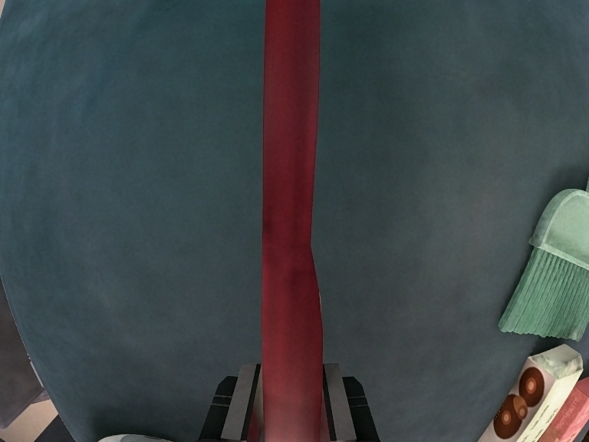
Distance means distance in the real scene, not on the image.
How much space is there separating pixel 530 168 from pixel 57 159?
1.021ft

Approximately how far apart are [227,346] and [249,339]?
1.6cm

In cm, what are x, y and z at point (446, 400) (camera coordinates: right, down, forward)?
(11.6, 13.8, 17.1)

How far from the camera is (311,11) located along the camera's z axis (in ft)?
0.197

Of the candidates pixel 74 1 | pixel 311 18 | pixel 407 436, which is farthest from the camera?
pixel 407 436

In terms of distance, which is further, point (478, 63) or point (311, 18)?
point (478, 63)

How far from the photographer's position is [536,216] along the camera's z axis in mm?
148

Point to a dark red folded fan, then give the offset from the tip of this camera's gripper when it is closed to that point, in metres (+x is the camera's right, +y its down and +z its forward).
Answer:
[291, 154], offset (0.001, -0.075, -0.022)

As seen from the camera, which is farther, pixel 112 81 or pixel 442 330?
pixel 442 330

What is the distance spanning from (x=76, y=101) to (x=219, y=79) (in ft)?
0.331

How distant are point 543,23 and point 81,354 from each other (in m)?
0.440

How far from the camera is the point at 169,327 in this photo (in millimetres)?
162

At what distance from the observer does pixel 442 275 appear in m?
0.154

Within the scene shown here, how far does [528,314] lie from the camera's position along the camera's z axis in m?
0.150

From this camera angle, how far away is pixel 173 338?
0.535 ft

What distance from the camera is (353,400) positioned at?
76mm

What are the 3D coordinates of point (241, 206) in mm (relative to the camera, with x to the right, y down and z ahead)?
(-28, -8, 149)

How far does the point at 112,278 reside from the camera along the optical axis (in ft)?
0.516
